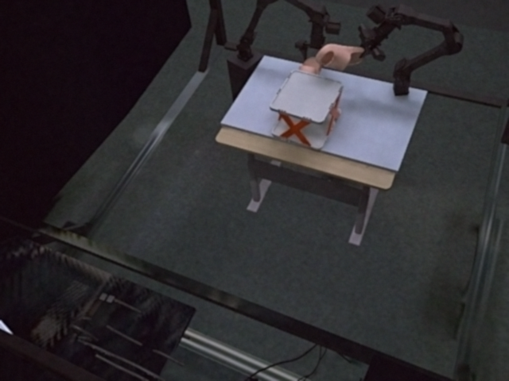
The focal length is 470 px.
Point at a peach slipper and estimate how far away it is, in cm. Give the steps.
Pixel: (345, 57)
Endpoints: (338, 70), (341, 46)
Size in pixels = sqrt((341 - 338)^2 + (70 - 46)^2) = 24 px
True size: about 10.0 cm
Distance = focal length * true size / size in pixels = 470 * 10.0 / 24 = 195.8 cm
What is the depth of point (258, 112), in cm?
219.6
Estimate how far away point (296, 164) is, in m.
2.032
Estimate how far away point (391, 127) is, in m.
2.075
